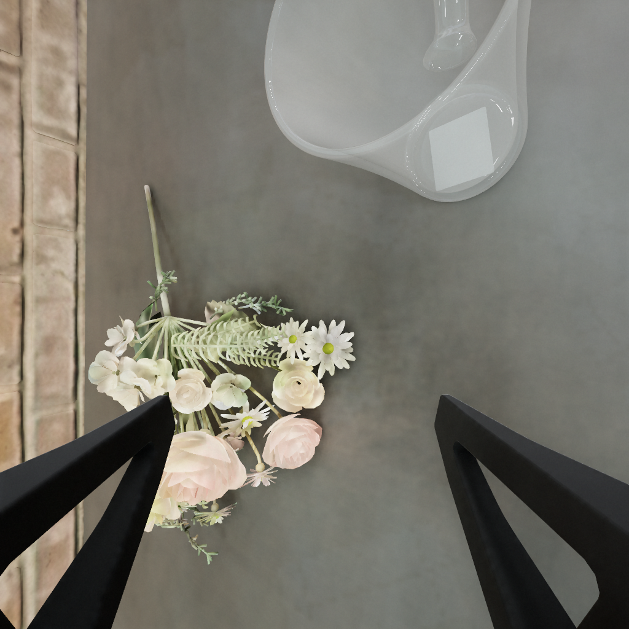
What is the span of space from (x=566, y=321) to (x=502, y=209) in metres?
0.059

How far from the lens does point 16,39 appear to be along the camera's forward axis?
0.415 meters

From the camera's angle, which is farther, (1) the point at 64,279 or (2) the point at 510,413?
(1) the point at 64,279

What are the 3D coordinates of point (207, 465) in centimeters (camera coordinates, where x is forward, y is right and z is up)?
(19.7, -6.2, -8.9)

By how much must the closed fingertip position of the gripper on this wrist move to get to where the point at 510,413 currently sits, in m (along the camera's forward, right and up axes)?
(0.047, 0.096, -0.015)

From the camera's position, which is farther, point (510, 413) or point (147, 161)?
point (147, 161)

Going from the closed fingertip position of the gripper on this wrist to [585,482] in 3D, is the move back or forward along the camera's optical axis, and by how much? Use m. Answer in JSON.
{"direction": "back", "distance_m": 0.053}

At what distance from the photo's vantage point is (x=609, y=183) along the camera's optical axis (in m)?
0.138

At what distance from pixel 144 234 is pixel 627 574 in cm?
41.9

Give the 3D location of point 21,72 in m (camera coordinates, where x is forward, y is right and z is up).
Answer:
(0.421, -0.366, 0.303)

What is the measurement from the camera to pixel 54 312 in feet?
1.495

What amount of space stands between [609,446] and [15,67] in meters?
0.667

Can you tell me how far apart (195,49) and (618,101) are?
33.3 centimetres

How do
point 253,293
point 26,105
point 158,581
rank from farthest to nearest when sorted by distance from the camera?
point 26,105, point 158,581, point 253,293

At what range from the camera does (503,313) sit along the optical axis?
0.161 metres

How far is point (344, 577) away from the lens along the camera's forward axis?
0.217 metres

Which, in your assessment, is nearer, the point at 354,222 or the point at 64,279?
the point at 354,222

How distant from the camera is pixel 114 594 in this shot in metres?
0.081

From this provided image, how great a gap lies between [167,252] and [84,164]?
26.6cm

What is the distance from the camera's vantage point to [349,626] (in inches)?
8.48

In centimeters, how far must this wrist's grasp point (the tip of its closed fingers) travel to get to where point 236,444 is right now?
16.9

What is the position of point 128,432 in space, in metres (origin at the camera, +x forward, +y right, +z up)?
(0.086, -0.047, -0.030)

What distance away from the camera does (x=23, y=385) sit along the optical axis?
17.15 inches

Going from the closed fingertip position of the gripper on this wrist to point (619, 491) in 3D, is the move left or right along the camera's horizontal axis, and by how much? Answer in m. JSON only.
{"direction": "right", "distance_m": 0.055}

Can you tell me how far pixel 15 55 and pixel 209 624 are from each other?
670mm

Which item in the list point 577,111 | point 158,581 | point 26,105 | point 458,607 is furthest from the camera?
point 26,105

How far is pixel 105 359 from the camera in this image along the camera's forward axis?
20.6cm
